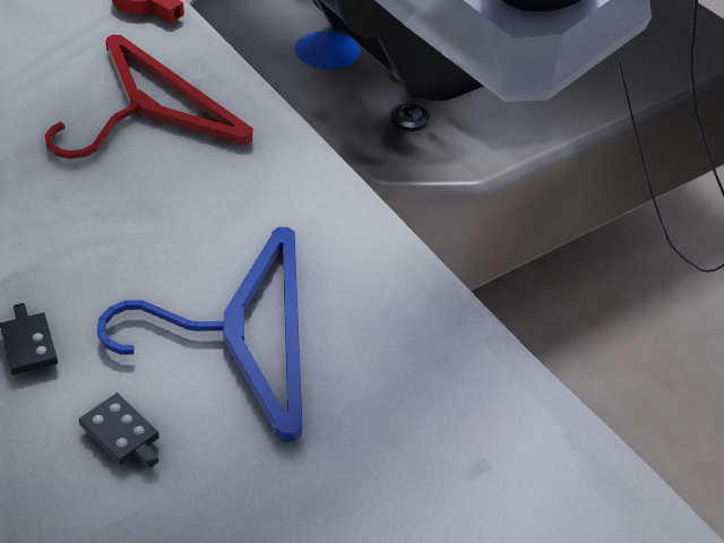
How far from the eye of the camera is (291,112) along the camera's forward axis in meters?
0.911

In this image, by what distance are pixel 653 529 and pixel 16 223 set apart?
50.3 cm

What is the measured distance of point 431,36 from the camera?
2.660 ft

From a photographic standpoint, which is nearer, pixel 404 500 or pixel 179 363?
pixel 404 500

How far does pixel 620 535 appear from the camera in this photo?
64.2 centimetres

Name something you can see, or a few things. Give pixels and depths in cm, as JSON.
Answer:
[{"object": "red hanger", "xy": [229, 122], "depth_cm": 86.6}, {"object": "blue hanger", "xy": [284, 242], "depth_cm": 77.1}]

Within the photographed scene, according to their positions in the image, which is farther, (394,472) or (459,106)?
(459,106)

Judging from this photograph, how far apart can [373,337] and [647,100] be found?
601mm

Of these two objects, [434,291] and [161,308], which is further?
[434,291]

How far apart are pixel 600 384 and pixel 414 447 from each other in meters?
0.624

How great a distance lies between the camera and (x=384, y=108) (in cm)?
114.8

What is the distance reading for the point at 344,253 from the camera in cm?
79.2

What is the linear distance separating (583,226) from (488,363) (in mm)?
557

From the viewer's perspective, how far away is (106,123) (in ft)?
2.807

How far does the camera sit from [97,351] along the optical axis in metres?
0.712

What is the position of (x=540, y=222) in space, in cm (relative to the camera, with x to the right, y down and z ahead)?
(20.0, -5.5, 117.7)

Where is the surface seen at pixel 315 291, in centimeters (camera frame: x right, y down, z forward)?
(-3.4, 1.4, 76.4)

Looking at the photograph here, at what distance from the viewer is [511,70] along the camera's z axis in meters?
0.755
